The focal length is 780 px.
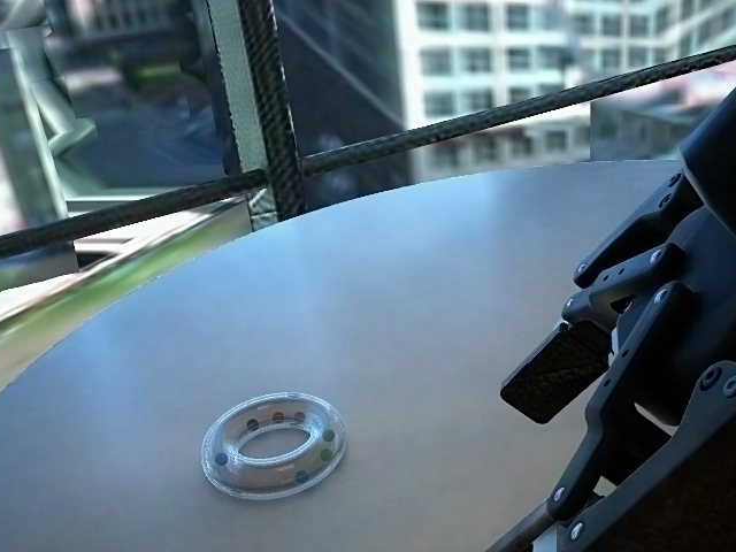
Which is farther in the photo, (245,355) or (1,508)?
(245,355)

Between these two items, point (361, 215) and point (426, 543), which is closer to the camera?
point (426, 543)

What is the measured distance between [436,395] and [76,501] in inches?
8.63

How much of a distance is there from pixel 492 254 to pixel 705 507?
1.734ft

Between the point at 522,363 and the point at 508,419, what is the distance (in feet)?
0.611

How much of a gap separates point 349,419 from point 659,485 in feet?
1.113

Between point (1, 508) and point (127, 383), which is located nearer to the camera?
point (1, 508)

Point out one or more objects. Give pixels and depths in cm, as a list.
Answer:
- clear ring [324, 422]: 44.6 cm

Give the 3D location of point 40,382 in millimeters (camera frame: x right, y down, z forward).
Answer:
(-234, 76, 568)

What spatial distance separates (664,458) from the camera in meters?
0.159

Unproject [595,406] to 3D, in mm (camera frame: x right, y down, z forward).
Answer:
(57, 33, 193)

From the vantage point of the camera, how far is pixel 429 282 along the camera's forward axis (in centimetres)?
64.2

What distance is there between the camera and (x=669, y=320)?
194mm

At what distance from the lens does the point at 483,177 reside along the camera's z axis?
86.2 centimetres

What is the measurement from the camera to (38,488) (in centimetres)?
45.9

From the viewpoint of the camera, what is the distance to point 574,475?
0.189 meters

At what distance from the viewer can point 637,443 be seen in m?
0.189

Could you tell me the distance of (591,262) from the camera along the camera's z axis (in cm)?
28.3
